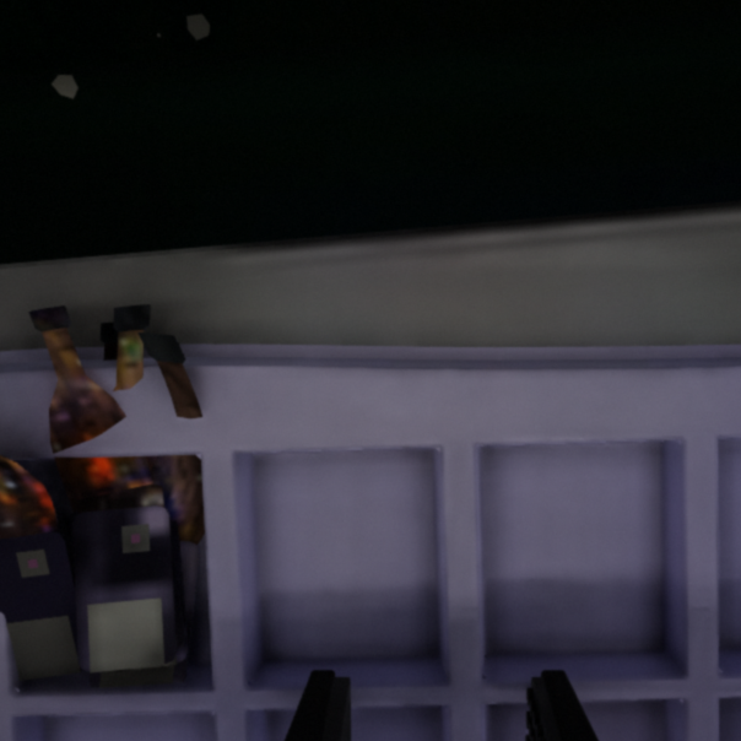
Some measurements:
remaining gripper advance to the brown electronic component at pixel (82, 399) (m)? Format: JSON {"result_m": 0.04}
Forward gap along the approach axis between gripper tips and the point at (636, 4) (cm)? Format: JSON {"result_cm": 7}
